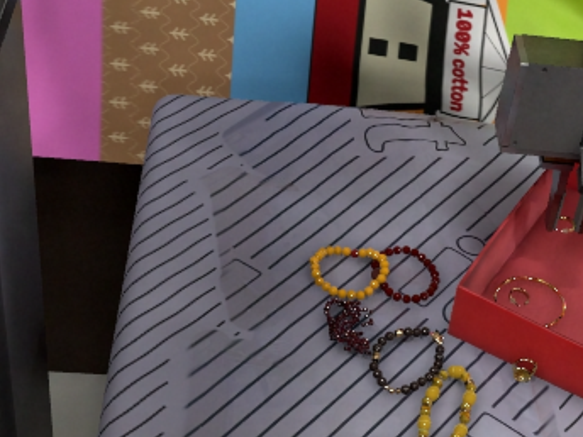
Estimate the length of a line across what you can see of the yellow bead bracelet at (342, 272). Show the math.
Actual size ≈ 6.3 cm
Edges: (312, 271), (387, 275)
Size in pixels = √((387 − 312)² + (275 − 271)²) = 75 px
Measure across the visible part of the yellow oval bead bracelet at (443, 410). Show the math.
Actual size ≈ 3.7 cm
Edges: (422, 405), (469, 418)
Size in pixels = √((469 − 422)² + (418 − 405)²) = 49 px
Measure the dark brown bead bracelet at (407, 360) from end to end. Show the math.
Actual size ≈ 5.4 cm
Edges: (373, 360), (441, 360)
Size in pixels = 441 − 373 = 68 px
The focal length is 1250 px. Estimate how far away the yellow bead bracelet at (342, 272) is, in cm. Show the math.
Depth = focal length × actual size ÷ size in pixels = 1250 × 6.3 ÷ 75 = 105.0 cm
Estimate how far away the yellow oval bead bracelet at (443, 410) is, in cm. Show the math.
Depth = focal length × actual size ÷ size in pixels = 1250 × 3.7 ÷ 49 = 94.4 cm
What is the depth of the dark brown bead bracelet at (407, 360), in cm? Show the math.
Depth = focal length × actual size ÷ size in pixels = 1250 × 5.4 ÷ 68 = 99.3 cm
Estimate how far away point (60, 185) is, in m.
1.374
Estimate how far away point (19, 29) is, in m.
0.844
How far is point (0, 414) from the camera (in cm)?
91.4
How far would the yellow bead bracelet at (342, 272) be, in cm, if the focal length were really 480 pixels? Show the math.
Depth = focal length × actual size ÷ size in pixels = 480 × 6.3 ÷ 75 = 40.3 cm
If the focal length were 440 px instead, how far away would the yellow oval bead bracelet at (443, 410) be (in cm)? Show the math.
Depth = focal length × actual size ÷ size in pixels = 440 × 3.7 ÷ 49 = 33.2 cm
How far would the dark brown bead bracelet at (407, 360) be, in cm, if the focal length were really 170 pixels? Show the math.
Depth = focal length × actual size ÷ size in pixels = 170 × 5.4 ÷ 68 = 13.5 cm
